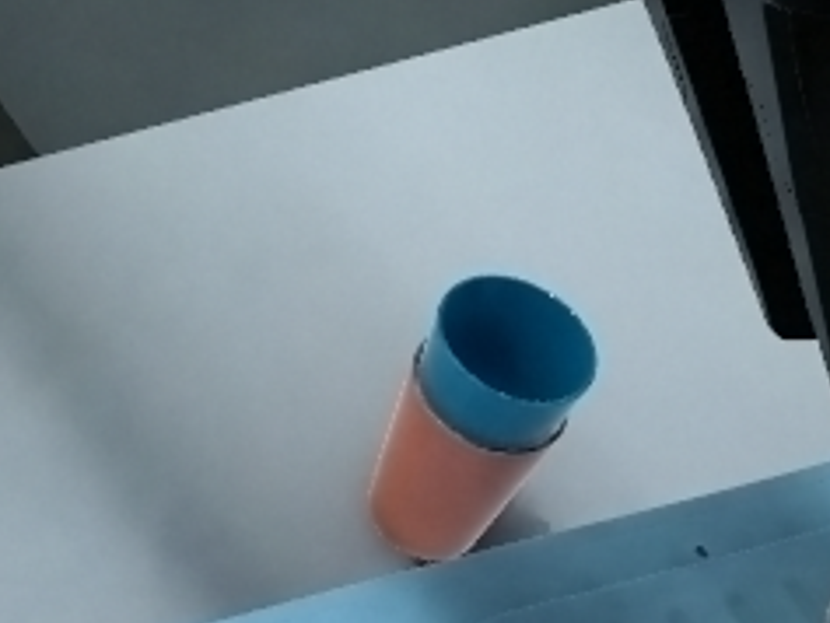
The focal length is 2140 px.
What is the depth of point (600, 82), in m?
0.718
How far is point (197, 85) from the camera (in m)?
1.370
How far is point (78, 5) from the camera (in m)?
1.472
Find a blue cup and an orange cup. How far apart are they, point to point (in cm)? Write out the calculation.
Blue cup: at (478, 358), depth: about 54.5 cm
Orange cup: at (443, 470), depth: about 52.2 cm
Gap across the image: about 2.7 cm
Depth gap = 54.5 - 52.2 = 2.3 cm
Distance = sqrt(gap across the image^2 + depth gap^2) = sqrt(2.7^2 + 2.3^2) = 3.5 cm
